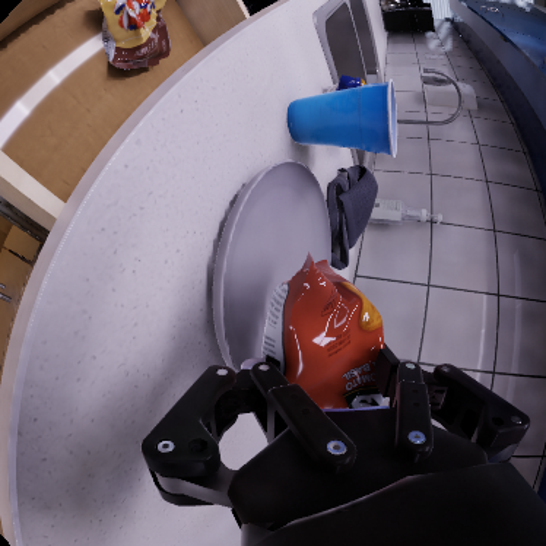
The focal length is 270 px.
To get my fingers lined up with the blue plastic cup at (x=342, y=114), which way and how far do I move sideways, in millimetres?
right: 36

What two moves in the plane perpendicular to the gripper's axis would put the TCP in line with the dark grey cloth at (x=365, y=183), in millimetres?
right: 126 / up: 157

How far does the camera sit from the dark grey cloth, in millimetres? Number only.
453

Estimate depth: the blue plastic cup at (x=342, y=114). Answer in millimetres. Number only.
237

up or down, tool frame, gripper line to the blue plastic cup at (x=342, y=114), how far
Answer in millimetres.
up: 195

